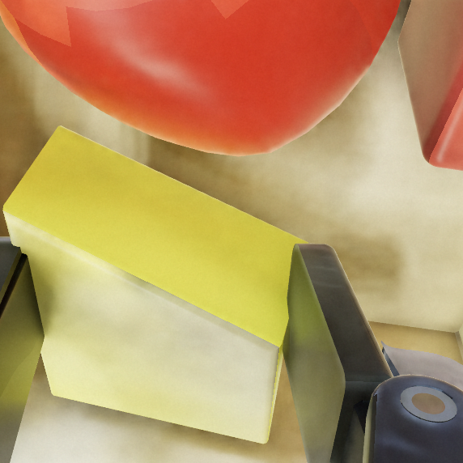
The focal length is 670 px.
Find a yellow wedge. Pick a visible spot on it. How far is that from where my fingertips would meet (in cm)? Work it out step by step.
Where the fingertips would meet: pixel (160, 279), depth ~ 12.0 cm
Yellow wedge: pixel (147, 309), depth ~ 11.0 cm
Ahead = object depth - fingertip depth = 11.0 - 12.0 = -1.0 cm
Right of the fingertips ~ -0.2 cm
Down from the fingertips ~ 0.4 cm
Distance = sqrt(ahead**2 + right**2 + down**2) = sqrt((-1.0)**2 + (-0.2)**2 + 0.4**2) = 1.1 cm
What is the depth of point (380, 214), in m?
0.154
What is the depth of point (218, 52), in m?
0.075
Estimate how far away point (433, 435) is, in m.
0.068
